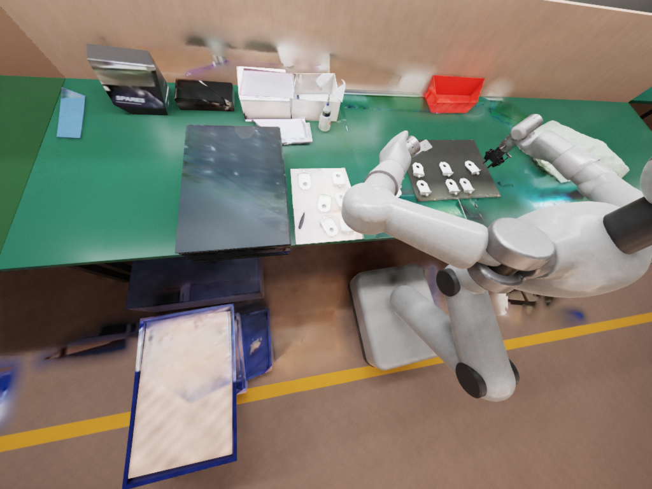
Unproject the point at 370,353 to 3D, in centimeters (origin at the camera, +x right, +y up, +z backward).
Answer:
(25.8, -63.6, -128.4)

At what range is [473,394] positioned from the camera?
764mm

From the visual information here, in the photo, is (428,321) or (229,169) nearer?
(229,169)

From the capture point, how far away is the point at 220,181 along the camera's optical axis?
784mm

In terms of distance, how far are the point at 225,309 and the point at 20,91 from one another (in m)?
1.328

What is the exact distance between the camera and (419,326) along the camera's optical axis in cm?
102.9

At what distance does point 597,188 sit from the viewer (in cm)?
70.2

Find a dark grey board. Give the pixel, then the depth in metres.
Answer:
(488, 188), 1.160 metres

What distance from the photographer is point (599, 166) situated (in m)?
0.719

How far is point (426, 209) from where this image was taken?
0.462m

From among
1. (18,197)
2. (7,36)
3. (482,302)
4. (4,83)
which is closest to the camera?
(482,302)

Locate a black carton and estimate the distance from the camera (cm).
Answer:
[141,80], 89.2 cm

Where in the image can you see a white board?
(307, 200)

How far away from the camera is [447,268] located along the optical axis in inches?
33.11

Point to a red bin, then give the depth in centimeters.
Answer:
(439, 95), 137.1 centimeters

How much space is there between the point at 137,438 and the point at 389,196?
4.194 feet

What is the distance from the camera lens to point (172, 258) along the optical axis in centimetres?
125.9

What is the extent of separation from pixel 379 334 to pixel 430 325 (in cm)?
36.7

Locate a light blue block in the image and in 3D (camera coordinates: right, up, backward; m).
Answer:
[70,119], at (-1.113, 0.545, -0.960)

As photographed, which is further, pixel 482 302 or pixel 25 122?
pixel 25 122

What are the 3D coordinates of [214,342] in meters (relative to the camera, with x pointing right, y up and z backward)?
(-0.506, -0.445, -1.004)

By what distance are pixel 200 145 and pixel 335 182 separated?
1.822 feet
